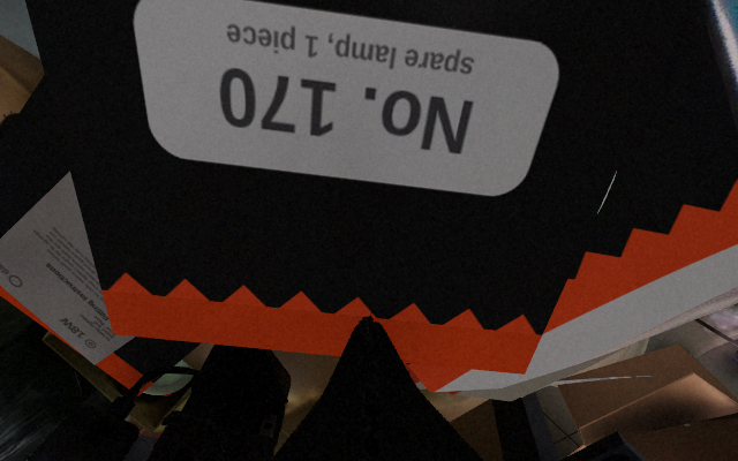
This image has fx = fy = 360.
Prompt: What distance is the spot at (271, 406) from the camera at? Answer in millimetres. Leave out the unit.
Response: 270

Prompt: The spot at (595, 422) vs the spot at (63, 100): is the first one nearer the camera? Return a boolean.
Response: False

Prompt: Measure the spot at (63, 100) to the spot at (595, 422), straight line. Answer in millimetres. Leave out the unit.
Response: 919

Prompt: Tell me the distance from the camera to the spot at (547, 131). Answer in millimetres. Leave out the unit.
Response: 112

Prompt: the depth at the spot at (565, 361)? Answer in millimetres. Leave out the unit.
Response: 225

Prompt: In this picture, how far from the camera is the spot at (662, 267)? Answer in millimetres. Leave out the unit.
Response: 191

